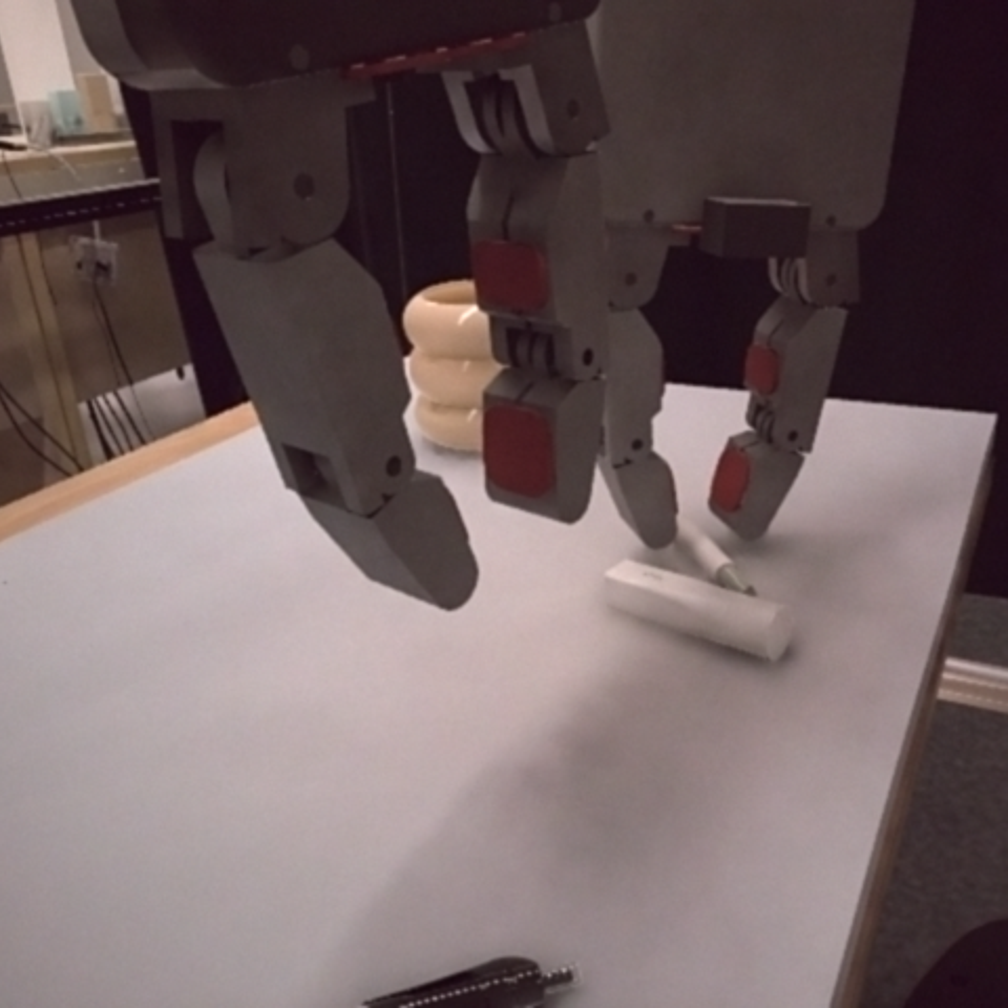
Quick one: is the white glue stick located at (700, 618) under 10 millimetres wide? no
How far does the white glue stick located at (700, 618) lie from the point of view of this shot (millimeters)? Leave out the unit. 437
